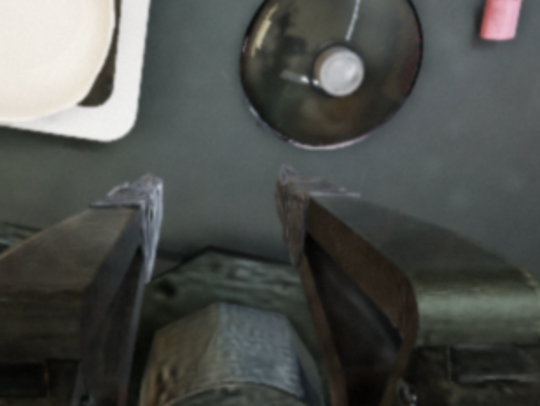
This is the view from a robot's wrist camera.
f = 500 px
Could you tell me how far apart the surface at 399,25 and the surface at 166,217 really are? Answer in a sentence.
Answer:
Going straight from the surface at 399,25 to the surface at 166,217 covers 19.8 cm.
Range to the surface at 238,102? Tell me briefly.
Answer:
The depth at the surface at 238,102 is 33.0 cm.
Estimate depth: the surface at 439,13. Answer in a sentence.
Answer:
From the viewpoint of this photo, the surface at 439,13 is 32.4 cm away.
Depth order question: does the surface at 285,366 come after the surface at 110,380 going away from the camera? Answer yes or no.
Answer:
Yes
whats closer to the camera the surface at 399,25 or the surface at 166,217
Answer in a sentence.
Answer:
Between the surface at 399,25 and the surface at 166,217, the one more in the foreground is the surface at 399,25.
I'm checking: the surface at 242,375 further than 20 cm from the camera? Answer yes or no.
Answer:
Yes
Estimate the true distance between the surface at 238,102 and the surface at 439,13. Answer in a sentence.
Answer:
distance from the surface at 238,102 to the surface at 439,13 is roughly 13.4 cm
